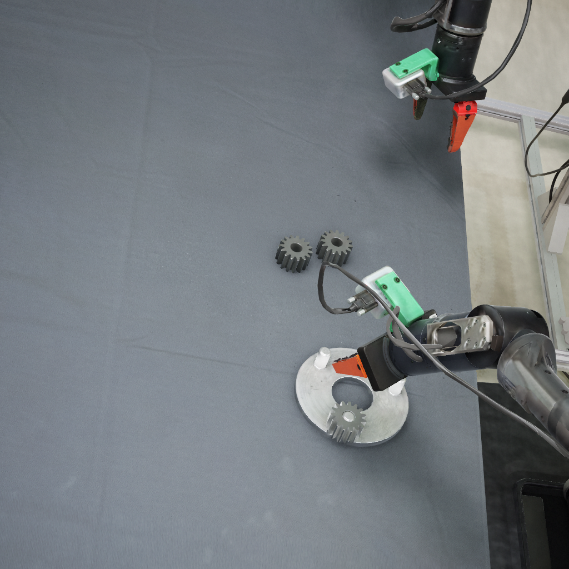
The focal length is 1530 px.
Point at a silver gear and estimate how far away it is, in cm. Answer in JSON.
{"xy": [340, 245], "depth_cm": 192.6}
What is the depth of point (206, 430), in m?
1.71
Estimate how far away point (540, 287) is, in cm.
329.2
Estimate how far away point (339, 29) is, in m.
2.24
